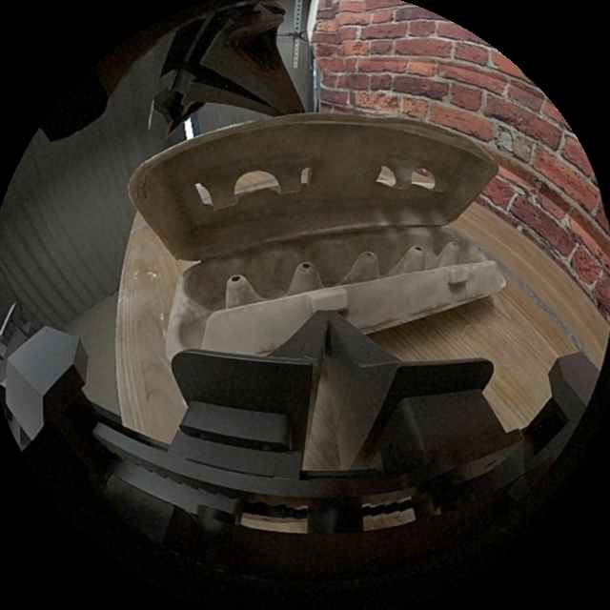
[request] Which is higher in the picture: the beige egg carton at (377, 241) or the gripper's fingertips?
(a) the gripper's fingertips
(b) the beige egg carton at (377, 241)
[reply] b
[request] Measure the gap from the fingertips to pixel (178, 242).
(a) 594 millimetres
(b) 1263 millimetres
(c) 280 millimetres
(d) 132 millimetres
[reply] d
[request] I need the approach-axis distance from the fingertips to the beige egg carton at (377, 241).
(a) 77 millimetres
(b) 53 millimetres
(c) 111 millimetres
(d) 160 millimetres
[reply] c
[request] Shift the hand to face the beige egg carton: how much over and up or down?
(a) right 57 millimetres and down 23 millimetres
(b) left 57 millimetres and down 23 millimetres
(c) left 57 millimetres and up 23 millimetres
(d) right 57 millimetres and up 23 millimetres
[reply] d
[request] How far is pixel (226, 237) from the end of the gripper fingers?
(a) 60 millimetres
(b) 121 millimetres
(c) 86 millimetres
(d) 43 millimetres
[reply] b
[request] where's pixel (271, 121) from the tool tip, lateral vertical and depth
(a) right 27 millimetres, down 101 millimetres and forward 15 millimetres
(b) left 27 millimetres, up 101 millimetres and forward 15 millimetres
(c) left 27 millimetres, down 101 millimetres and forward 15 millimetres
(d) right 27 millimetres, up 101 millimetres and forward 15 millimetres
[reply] b
